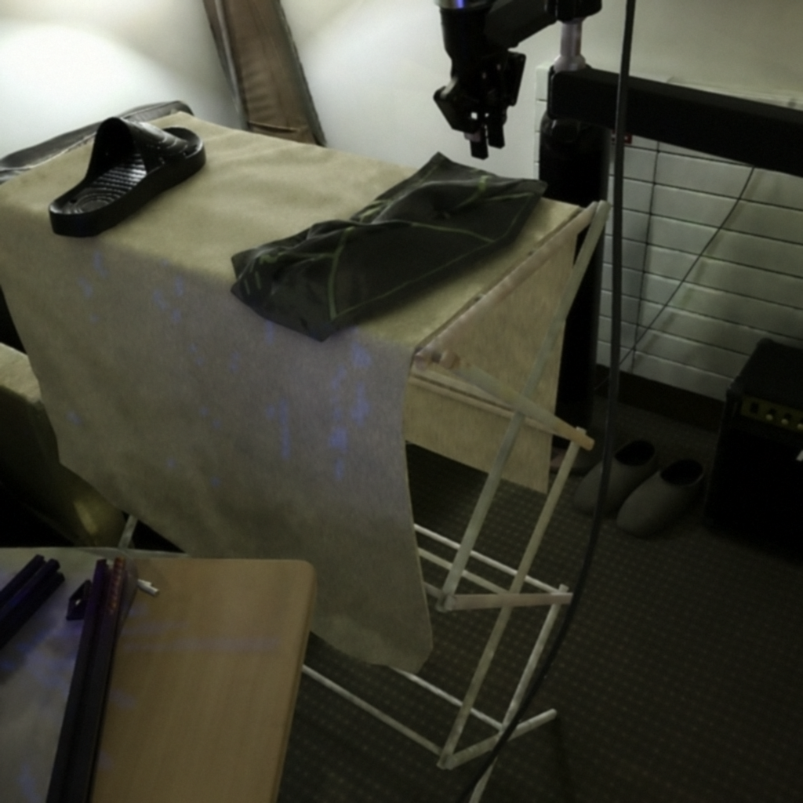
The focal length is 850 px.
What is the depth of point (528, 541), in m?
1.97
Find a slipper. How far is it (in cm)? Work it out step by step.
Pixel: (652, 504)
Endpoints: (648, 479), (678, 516)
Size in the image = sqrt((678 - 648)^2 + (516 - 479)^2) = 48 px
Physical size: about 10.9 cm
Depth = focal length * physical size / size in the image = 850 * 10.9 / 48 = 193.0 cm
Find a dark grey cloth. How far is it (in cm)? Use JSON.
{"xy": [325, 286], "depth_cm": 84.3}
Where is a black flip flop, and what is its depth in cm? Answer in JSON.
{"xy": [128, 172], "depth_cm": 114.0}
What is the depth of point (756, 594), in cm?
180.6
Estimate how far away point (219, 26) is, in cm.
227.9
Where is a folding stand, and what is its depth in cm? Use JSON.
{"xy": [483, 308], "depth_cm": 84.6}
